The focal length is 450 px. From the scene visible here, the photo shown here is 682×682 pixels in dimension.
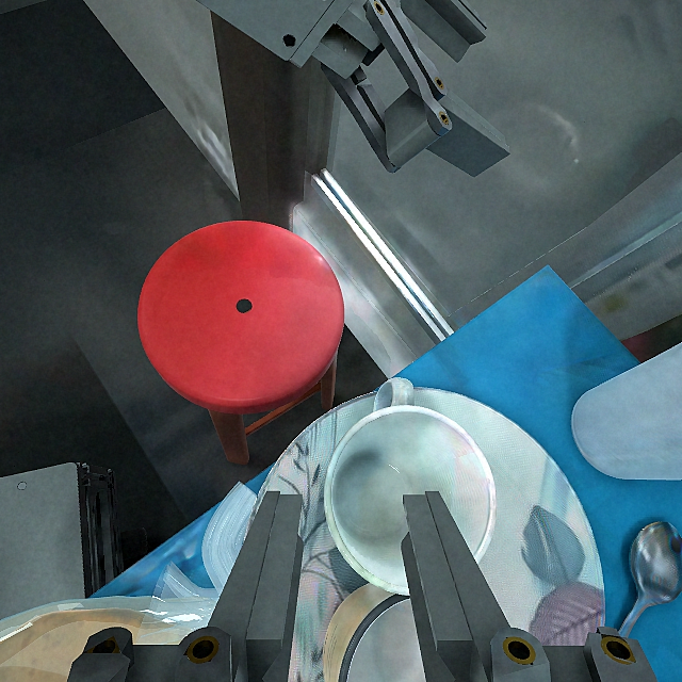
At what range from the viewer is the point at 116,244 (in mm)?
1102

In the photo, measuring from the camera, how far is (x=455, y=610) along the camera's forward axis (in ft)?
0.34

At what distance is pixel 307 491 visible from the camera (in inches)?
11.70

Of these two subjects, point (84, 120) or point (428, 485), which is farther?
point (84, 120)

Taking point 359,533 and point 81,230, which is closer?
point 359,533

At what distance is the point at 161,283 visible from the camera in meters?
0.61

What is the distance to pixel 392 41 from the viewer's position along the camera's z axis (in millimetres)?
177

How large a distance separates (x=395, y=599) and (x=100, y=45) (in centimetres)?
164.4

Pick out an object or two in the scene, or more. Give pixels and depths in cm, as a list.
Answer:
- metal spoon (656, 578): 31.3 cm
- red stool (207, 290): 62.2 cm

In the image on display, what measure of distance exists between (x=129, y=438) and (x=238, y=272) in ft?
1.74

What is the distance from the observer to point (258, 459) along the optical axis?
0.97m

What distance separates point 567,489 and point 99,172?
1.28 meters

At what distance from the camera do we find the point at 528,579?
30.0 centimetres

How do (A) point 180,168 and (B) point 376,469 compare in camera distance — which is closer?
(B) point 376,469

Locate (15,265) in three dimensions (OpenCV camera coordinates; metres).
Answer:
(-0.758, -0.175, 1.050)

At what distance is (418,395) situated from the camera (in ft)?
1.06

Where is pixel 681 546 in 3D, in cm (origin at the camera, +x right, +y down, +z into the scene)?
(24.1, 14.5, 31.9)
